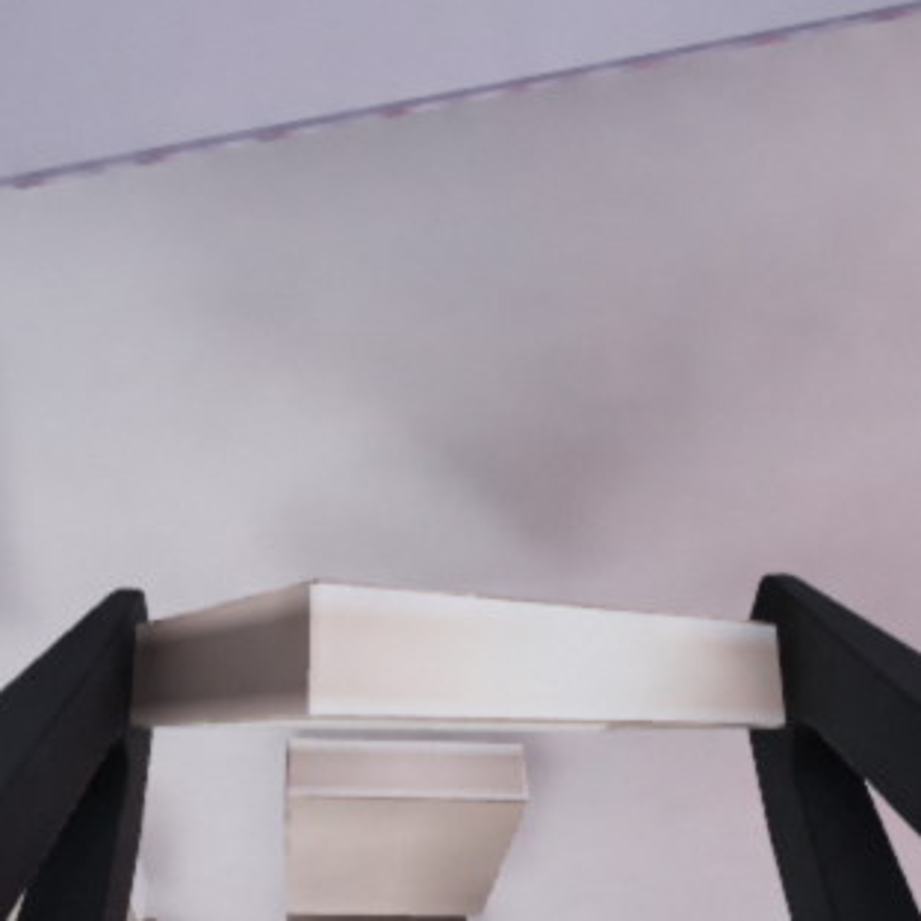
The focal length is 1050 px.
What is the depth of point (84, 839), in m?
0.098
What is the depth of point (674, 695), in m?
0.093
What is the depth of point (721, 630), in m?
0.098
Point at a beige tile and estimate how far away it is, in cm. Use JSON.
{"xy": [429, 677], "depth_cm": 7.9}
